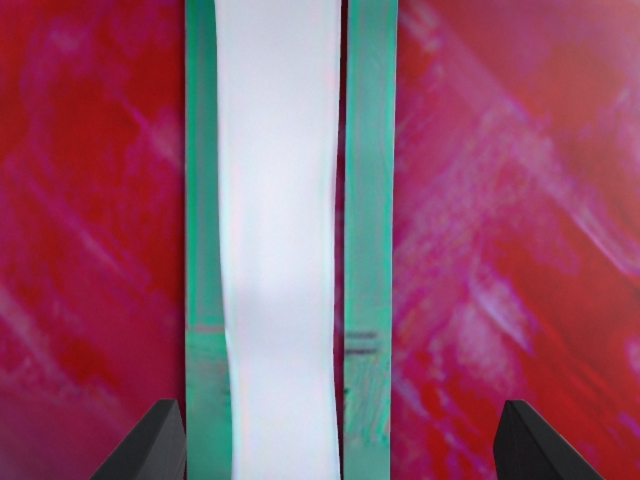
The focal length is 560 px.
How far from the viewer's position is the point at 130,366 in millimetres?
183

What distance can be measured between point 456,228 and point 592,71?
6.5 centimetres

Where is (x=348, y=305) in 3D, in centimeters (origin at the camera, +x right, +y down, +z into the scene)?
(0.9, 2.1, 17.9)

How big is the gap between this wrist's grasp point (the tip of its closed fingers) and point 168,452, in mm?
29

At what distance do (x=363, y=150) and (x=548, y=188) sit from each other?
6.1 cm

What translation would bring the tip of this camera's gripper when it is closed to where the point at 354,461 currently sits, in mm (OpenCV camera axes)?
(8, 40, 84)

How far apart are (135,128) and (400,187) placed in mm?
86

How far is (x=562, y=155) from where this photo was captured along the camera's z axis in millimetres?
178

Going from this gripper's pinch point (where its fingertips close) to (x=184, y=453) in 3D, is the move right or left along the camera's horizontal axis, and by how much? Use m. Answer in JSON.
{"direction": "left", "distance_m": 0.028}

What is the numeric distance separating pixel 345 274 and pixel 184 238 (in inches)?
2.08

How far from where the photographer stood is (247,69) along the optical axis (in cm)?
8.6

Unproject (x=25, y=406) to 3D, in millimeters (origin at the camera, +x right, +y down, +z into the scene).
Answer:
(-97, 55, 184)

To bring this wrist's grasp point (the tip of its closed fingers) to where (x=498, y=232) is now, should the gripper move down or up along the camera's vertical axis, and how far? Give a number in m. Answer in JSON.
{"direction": "up", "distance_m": 0.034}

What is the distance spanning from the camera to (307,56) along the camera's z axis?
0.083 m

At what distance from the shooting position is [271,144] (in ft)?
0.293

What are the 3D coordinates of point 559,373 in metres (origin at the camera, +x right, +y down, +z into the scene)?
(0.079, 0.044, 0.183)

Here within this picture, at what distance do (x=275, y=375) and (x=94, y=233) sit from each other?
0.342ft

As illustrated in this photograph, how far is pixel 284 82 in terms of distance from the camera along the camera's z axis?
3.37 inches

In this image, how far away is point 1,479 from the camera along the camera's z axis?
186mm

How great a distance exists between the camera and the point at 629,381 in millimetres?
184

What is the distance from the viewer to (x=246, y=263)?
0.093 meters

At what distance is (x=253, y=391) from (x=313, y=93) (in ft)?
0.177
